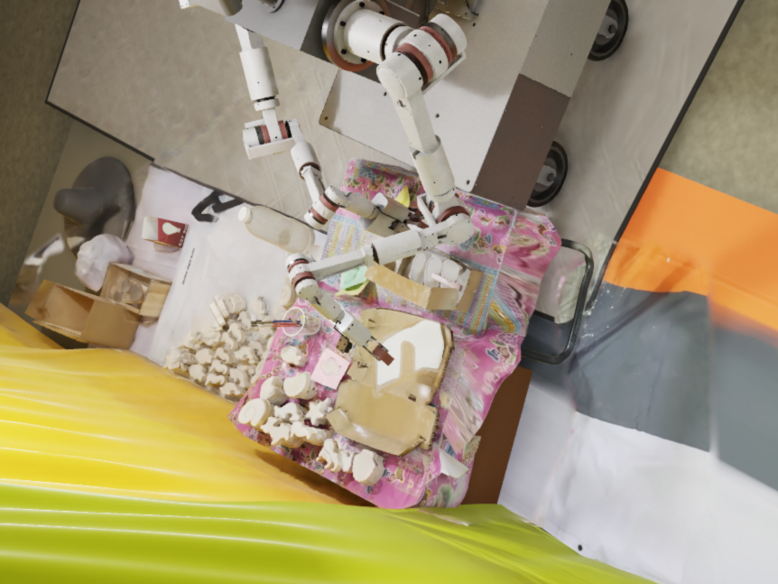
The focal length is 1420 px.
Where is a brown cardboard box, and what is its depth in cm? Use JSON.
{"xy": [67, 303], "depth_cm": 454.7}
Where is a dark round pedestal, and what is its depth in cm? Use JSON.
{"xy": [80, 204], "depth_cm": 457.2}
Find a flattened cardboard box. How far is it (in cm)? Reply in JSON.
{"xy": [392, 429], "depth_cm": 326.9}
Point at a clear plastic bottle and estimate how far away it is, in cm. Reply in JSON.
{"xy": [289, 237], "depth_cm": 395.0}
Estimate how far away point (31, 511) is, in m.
2.302
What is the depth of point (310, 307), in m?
3.529
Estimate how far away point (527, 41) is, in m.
3.090
